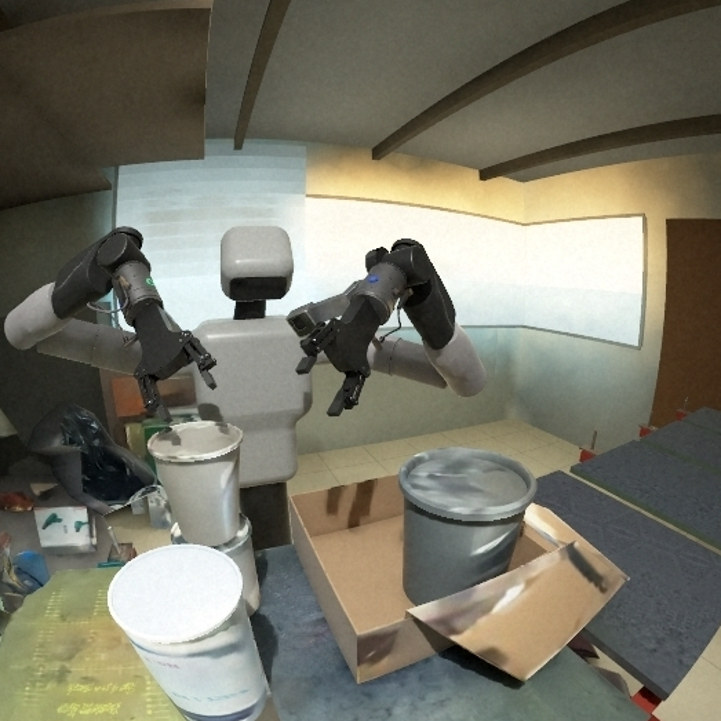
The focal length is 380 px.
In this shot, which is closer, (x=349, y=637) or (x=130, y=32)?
(x=349, y=637)

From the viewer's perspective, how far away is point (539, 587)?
389mm

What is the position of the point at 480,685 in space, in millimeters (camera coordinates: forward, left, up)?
(340, -153, -404)

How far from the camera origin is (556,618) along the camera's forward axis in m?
0.360

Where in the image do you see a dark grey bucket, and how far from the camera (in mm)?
(451, 556), 433 mm

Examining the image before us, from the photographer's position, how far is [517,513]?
1.357 feet

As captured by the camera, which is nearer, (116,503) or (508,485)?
(508,485)

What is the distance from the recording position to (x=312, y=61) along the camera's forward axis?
1.494 metres

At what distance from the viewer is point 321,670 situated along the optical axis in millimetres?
378

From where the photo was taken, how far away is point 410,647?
14.80 inches

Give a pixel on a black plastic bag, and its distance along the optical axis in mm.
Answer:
[91, 465], 1406 mm

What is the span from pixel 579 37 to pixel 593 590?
1801 mm

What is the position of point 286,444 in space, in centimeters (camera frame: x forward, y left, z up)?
(83.5, 16.8, -18.8)

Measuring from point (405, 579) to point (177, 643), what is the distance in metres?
0.373

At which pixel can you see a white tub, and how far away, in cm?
(185, 633), 23.0 cm

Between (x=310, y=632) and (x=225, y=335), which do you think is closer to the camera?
(x=310, y=632)

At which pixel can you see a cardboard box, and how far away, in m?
(359, 598), 0.508 m

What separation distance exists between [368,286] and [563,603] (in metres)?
0.496

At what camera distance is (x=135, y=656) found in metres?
0.351

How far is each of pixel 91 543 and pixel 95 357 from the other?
1.196m

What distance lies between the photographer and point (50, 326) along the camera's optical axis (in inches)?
20.32
